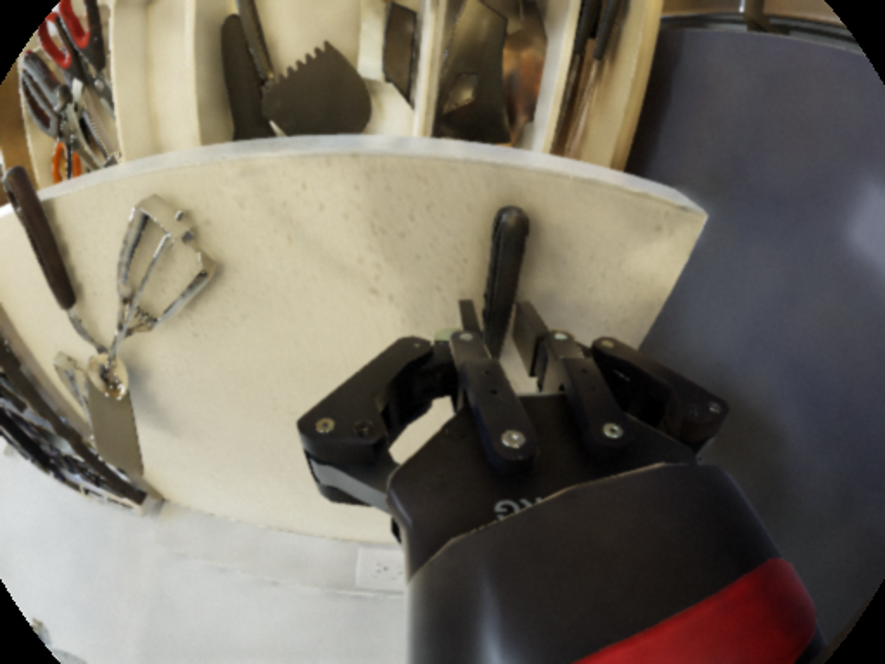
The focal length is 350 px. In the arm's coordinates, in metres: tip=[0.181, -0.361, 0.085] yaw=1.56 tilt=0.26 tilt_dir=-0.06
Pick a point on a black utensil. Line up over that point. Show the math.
Black utensil: at (235, 51)
Where the gripper would land: (491, 311)
Gap right in the image ≈ -0.198 m
Gap up in the image ≈ 0.151 m
Image right, in the arm's axes = (cos(yaw), sin(yaw)) = (cos(1.56), sin(1.56)) = (0.011, 1.000)
Image up, in the arm's axes = (-sin(yaw), cos(yaw)) = (-1.000, 0.011)
Move = gap right × image right + gap up × image up = -0.198 × (0.011, 1.000) + 0.151 × (-1.000, 0.011) = (-0.153, -0.196) m
Goal = tip + move = (0.181, -0.361) + (-0.153, -0.196) = (0.028, -0.557) m
Length of the move = √((-0.153)² + (-0.196)²) = 0.249 m
Lined up already (within 0.02 m)? 0.249 ≥ 0.02, so no
